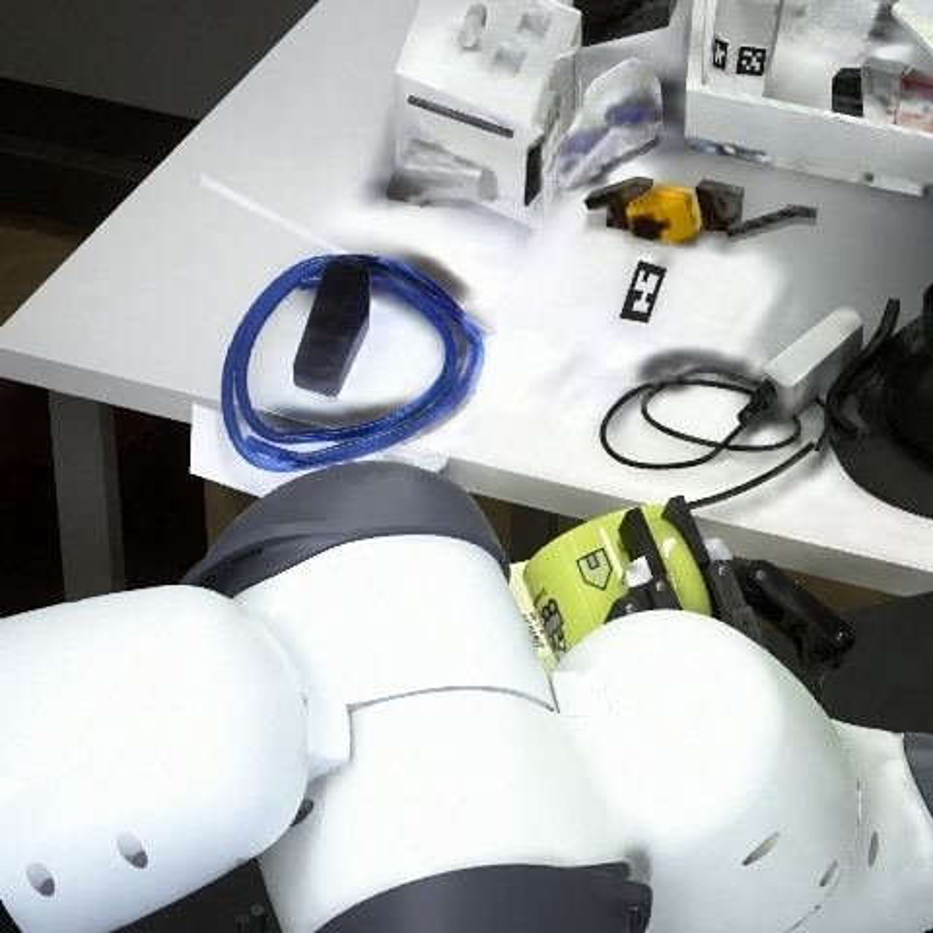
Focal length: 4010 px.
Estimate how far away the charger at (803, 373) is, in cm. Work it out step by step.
Actual size ~ 3.6 cm
Opposite edges: (783, 350), (822, 394)
Size in pixels = sqrt((822 - 783)**2 + (394 - 350)**2) = 59 px
Depth = focal length * actual size / size in pixels = 4010 * 3.6 / 59 = 244.7 cm
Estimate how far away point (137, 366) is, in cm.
238.4
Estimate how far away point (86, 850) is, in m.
1.256
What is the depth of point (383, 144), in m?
2.602
